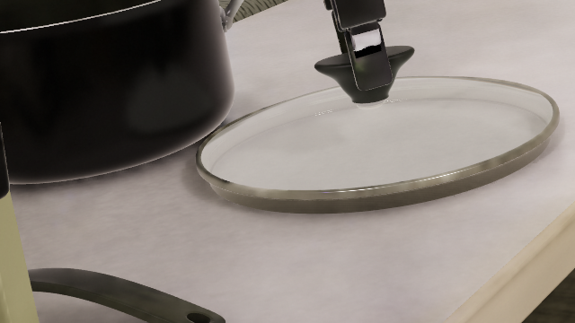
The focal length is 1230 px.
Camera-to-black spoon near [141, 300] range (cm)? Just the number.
57.7
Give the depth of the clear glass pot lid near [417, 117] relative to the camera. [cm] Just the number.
74.4
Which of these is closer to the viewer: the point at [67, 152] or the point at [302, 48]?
point at [67, 152]
